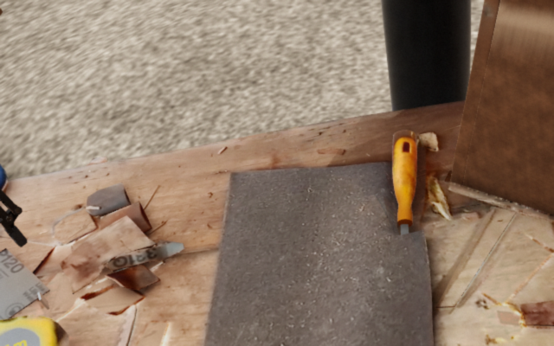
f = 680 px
1. How far into the scene is the pale yellow-brown scrap @ (438, 201), counting from the camera, in centimeters? Digits only.
60.2
2. Say the depth of the narrow grey strip @ (133, 259). (Unit: centimeters) Digits only.
62.1
3. What's the depth to the point at (415, 165), in centimeters? Digits only.
61.4
